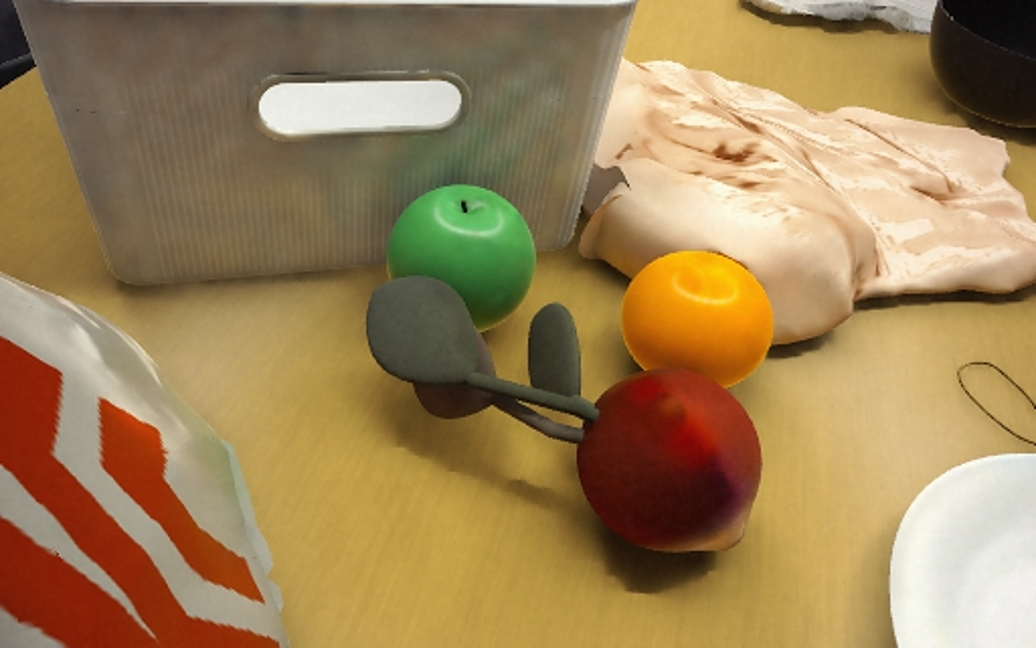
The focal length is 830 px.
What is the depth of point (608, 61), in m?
0.43
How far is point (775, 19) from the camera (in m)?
0.83
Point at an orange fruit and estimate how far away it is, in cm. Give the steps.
Location: (695, 335)
Edge pixels: (623, 299), (772, 332)
Size in the image = √((772 − 623)² + (332 − 299)²) = 153 px
Physical size ≈ 7.6 cm
Depth = focal length × physical size ÷ size in the image = 830 × 7.6 ÷ 153 = 41.2 cm
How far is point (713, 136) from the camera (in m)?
0.56
